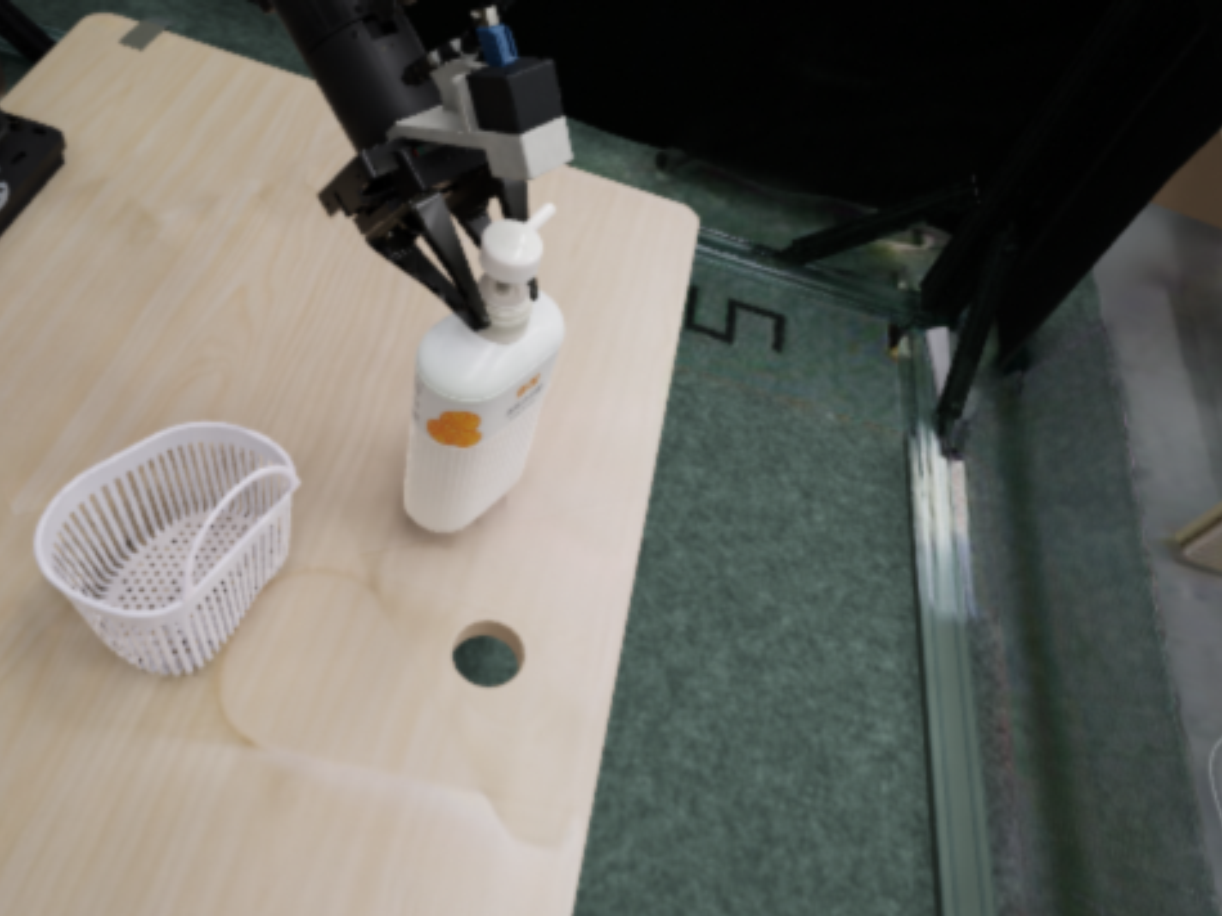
- the small white basket seen at (212,580) - width: 5.6 in.
